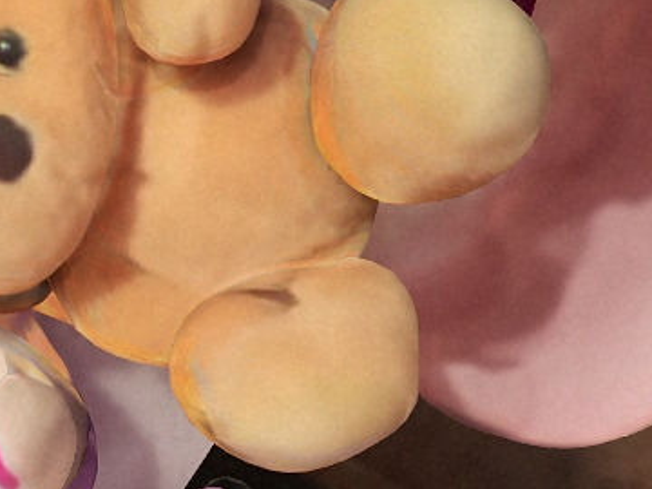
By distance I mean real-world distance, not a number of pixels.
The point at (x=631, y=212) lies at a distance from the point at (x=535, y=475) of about 0.900 m.
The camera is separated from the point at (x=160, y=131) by 0.353 m.
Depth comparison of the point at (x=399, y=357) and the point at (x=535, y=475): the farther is the point at (x=535, y=475).
